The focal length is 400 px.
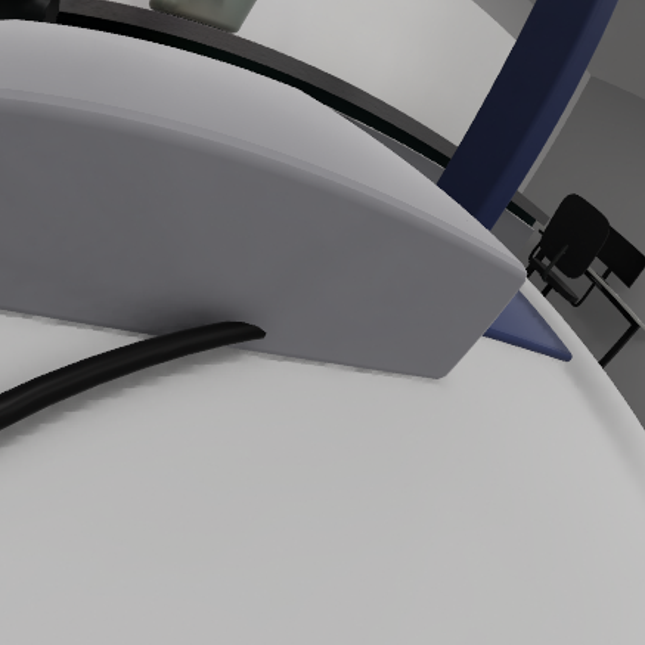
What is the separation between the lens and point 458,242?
0.106m

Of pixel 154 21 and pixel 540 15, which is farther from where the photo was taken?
pixel 154 21

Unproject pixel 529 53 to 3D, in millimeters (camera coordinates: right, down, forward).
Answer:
(158, -189, 221)

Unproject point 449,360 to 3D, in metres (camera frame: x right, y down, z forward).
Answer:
(0.047, 0.014, 0.143)

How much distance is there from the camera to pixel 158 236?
0.078m

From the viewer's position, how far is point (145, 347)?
0.260ft

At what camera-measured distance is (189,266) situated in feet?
0.281

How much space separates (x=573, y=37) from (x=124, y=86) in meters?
0.280

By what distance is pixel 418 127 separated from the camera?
884 mm

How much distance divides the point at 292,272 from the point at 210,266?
2.0 centimetres

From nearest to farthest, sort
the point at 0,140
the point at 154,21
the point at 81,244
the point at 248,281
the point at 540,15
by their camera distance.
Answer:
1. the point at 0,140
2. the point at 81,244
3. the point at 248,281
4. the point at 540,15
5. the point at 154,21

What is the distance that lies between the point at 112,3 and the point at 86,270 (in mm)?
790

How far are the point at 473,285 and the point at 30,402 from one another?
11.9 centimetres

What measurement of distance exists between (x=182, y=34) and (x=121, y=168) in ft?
2.542

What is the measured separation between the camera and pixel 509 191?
0.829ft

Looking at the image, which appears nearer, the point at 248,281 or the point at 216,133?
the point at 216,133

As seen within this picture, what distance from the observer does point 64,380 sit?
6.3cm

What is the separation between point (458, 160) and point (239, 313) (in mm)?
253

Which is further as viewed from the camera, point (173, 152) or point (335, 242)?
point (335, 242)

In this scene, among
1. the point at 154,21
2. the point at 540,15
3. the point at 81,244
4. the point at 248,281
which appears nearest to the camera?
the point at 81,244

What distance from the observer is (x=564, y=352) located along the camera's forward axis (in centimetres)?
26.7

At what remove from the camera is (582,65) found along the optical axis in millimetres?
197

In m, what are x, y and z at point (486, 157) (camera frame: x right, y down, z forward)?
(0.121, -0.116, 0.258)
